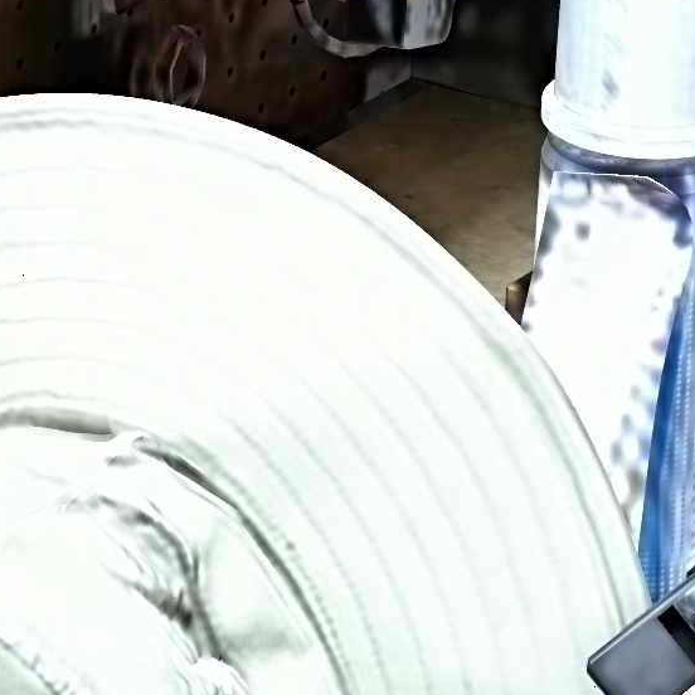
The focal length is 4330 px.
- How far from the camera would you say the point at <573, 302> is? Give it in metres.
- Relative to the camera, the point at <573, 302> sits at a depth of 1.49 meters.
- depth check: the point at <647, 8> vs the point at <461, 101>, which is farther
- Comparing the point at <647, 8> with the point at <461, 101>, the object at greater depth is the point at <461, 101>.
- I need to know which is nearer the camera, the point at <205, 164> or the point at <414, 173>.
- Comparing the point at <205, 164> and the point at <414, 173>, the smaller distance from the camera belongs to the point at <205, 164>.
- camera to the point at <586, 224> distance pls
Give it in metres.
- From where the picture was taken, the point at <586, 224> is about 1.49 meters away.
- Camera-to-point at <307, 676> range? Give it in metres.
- The image puts the point at <307, 676> at a depth of 1.09 meters.
